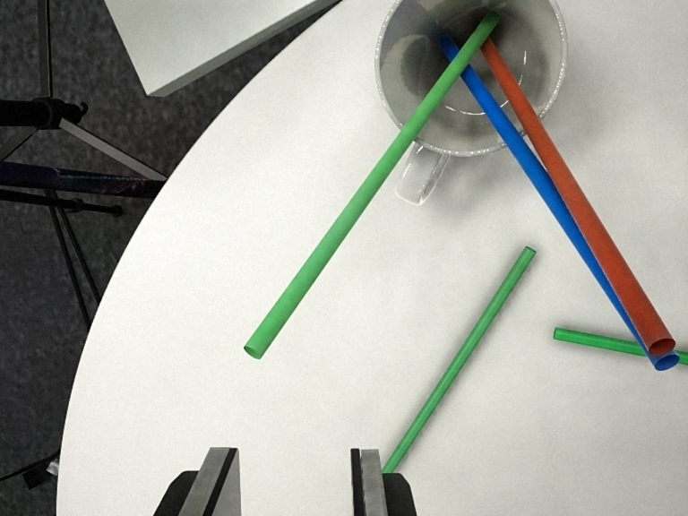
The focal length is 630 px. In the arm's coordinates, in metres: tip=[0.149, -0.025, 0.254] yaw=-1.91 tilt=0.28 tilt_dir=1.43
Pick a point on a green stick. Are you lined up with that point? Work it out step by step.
Green stick: pixel (328, 248)
Spot straight below the gripper: (440, 255)
Gap right in the picture ≈ -0.027 m
Gap up in the picture ≈ 0.036 m
Picture right, in the arm's axes = (cos(yaw), sin(yaw)) = (cos(-1.91), sin(-1.91)) = (-0.333, -0.943)
Picture up, in the arm's axes = (-sin(yaw), cos(yaw)) = (0.943, -0.333)
Move = gap right × picture right + gap up × picture up = -0.027 × (-0.333, -0.943) + 0.036 × (0.943, -0.333) = (0.043, 0.013) m
New position = tip + move = (0.149, -0.025) + (0.043, 0.013) = (0.192, -0.012) m
Distance to move = √(0.043² + 0.013²) = 0.045 m
Lined up (within 0.02 m)? 0.045 ≥ 0.02, so no
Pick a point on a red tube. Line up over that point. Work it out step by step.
Red tube: pixel (649, 330)
Spot straight below the gripper: (440, 255)
Gap right in the picture ≈ 0.091 m
Gap up in the picture ≈ 0.026 m (measured parallel to the ground, though from here the point appears below the landing spot)
Picture right, in the arm's axes = (cos(yaw), sin(yaw)) = (cos(-1.91), sin(-1.91)) = (-0.333, -0.943)
Picture up, in the arm's axes = (-sin(yaw), cos(yaw)) = (0.943, -0.333)
Move = gap right × picture right + gap up × picture up = 0.091 × (-0.333, -0.943) + 0.026 × (0.943, -0.333) = (-0.006, -0.094) m
New position = tip + move = (0.149, -0.025) + (-0.006, -0.094) = (0.143, -0.119) m
Distance to move = √((-0.006)² + (-0.094)²) = 0.094 m
Already lined up (within 0.02 m)? 0.094 ≥ 0.02, so no
